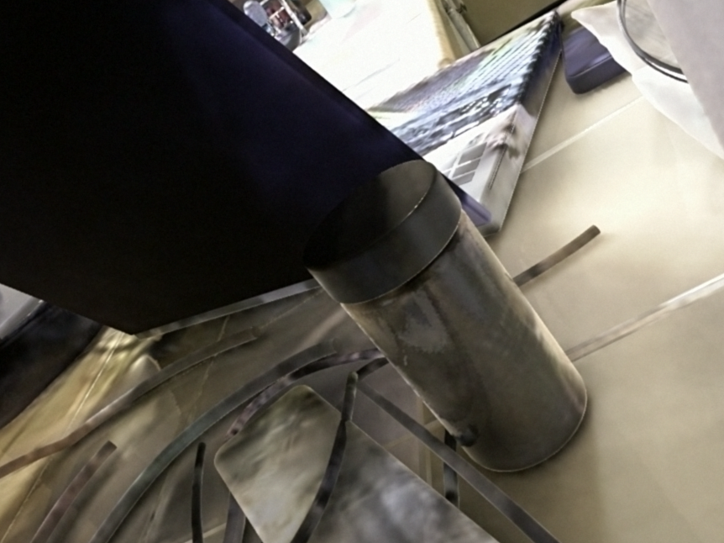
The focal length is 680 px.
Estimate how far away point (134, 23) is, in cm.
23.9
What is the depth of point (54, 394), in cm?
59.5
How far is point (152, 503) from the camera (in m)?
0.337
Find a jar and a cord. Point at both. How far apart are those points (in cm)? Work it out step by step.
Jar: pixel (509, 374), depth ~ 19.2 cm
Cord: pixel (209, 352), depth ~ 42.6 cm
Difference in the image plane ~ 13.7 cm
Depth difference = 42.6 - 19.2 = 23.4 cm
Distance = sqrt(difference in the image plane**2 + depth difference**2) = sqrt(13.7**2 + 23.4**2) = 27.1 cm
